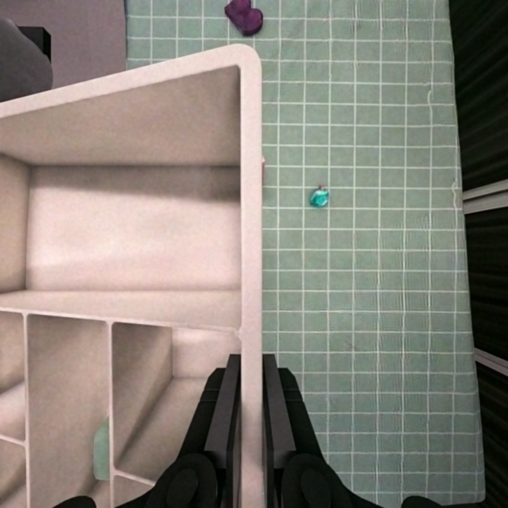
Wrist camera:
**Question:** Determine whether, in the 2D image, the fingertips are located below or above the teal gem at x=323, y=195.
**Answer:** below

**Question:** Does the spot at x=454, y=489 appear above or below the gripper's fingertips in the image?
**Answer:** below

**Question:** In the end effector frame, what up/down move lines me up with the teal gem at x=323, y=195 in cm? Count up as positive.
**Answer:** 15.6

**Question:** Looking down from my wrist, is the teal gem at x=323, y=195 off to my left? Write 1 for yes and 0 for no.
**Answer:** 0

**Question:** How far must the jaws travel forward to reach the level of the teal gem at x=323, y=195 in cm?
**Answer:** 21.2

